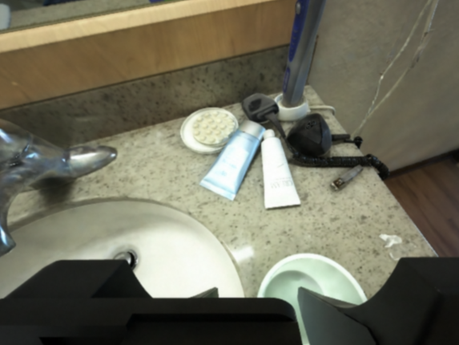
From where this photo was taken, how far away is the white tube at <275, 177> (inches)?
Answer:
~10.1 inches
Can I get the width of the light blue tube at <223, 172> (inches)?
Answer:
~1.8 inches
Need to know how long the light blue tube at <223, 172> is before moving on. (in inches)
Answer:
~3.7 inches
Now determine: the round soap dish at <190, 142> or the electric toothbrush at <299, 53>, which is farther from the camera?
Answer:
The round soap dish
